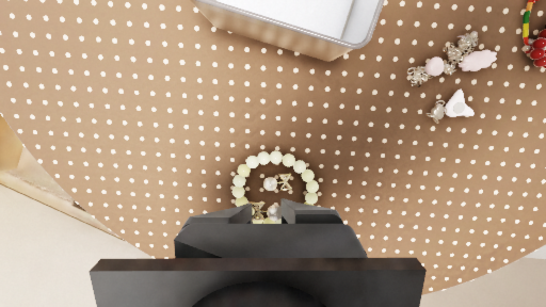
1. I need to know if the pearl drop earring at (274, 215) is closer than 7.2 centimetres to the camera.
No
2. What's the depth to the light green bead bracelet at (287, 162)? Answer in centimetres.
20.1 centimetres.
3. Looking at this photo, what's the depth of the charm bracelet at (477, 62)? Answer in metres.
0.185 metres or so.
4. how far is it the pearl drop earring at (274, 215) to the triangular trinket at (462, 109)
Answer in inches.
Approximately 6.3 inches.
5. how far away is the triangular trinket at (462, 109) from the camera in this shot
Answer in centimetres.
Looks like 19.3 centimetres.
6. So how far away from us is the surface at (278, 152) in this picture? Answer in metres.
Depth: 0.202 metres.
